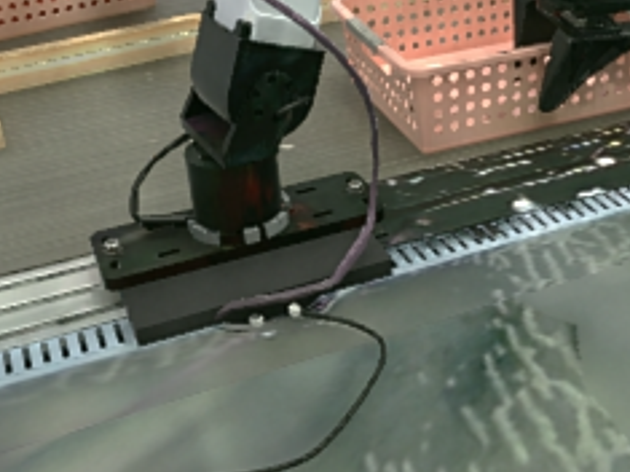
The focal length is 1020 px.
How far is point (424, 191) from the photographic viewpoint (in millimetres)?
809

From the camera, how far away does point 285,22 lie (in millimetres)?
660

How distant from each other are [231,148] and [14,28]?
61.7cm

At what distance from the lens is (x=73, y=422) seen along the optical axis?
0.62 m

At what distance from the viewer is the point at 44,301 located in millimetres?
743

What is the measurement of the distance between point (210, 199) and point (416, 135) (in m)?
0.23

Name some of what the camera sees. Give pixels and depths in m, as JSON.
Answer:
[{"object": "wooden clothes rack", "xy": [140, 38], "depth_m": 1.095}]

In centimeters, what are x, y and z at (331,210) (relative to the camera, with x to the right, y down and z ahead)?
(1.3, -1.9, 75.1)

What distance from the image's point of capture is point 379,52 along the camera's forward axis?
86.1 centimetres

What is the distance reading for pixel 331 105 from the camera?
0.97 metres

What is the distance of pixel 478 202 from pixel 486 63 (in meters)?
0.12

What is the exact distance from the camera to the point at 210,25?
68.8 centimetres

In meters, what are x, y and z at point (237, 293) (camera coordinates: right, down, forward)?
(-0.048, 0.036, 0.689)

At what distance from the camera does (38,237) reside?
2.656 feet

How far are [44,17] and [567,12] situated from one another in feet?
2.15
